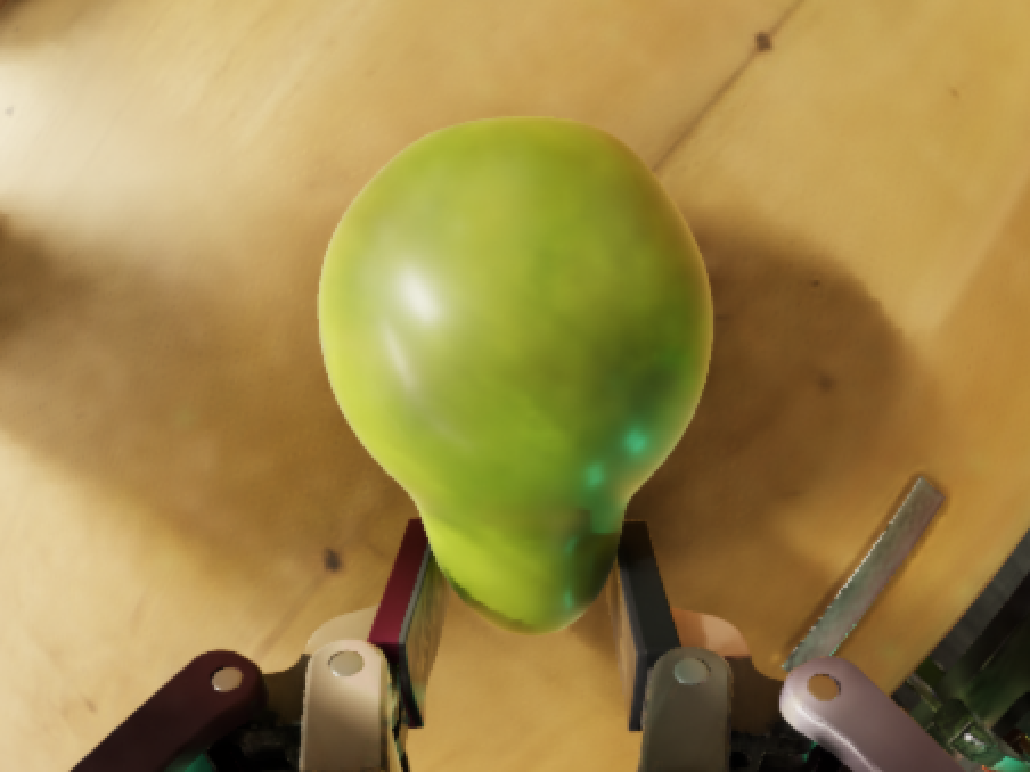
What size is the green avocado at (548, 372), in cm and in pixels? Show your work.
True size ~ 5.9 cm
Endpoints: (408, 148), (628, 499)
Size in pixels = sqrt((628 - 408)**2 + (499 - 148)**2) = 414 px
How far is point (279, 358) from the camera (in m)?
0.139
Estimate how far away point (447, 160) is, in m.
0.083
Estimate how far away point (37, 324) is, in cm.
14.0
